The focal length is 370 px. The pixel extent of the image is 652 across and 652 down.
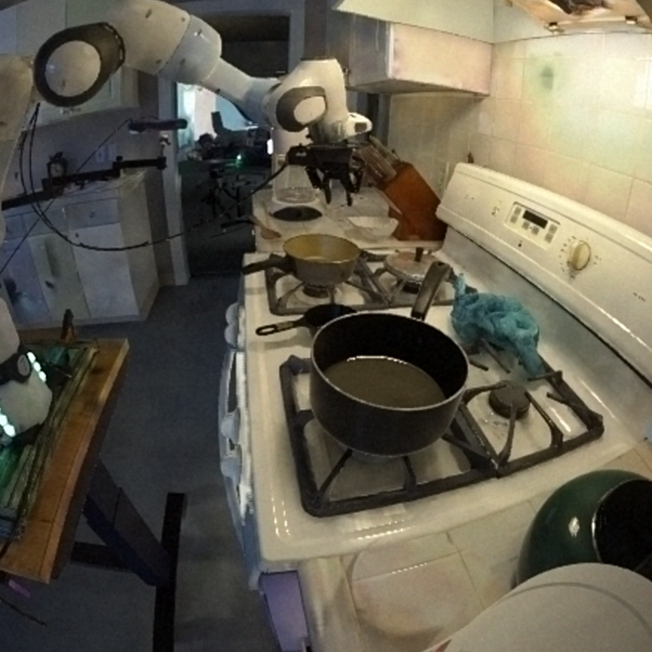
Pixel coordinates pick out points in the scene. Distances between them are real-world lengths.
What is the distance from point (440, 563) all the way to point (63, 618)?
4.354ft

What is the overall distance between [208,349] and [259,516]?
1.83m

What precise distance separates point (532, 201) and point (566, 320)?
0.24 meters

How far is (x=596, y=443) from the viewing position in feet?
1.39

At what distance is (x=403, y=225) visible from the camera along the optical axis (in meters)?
1.00

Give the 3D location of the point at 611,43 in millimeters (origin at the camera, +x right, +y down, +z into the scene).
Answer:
(535, -513, 388)

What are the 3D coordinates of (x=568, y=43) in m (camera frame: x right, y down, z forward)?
(0.510, -0.578, 0.486)

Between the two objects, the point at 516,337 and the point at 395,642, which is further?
the point at 516,337

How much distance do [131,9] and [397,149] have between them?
133.0 centimetres

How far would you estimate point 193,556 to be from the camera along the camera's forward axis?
41.62 inches

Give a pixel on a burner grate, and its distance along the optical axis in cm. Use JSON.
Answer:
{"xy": [302, 468], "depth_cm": 39.0}

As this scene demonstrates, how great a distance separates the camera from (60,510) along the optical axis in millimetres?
433

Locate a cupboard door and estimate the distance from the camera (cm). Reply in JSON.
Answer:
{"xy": [366, 55], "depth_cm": 84.4}

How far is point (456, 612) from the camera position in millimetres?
249

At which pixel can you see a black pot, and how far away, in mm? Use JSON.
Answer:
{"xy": [404, 400], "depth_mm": 455}

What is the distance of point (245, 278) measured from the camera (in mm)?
791

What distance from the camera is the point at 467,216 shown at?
0.82m

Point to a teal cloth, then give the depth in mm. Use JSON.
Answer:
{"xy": [495, 324], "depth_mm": 592}

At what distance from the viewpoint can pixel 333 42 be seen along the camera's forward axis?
3.619 feet

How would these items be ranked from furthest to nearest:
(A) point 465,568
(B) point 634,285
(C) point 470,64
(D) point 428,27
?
1. (C) point 470,64
2. (D) point 428,27
3. (B) point 634,285
4. (A) point 465,568

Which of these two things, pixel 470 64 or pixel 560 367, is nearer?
pixel 560 367
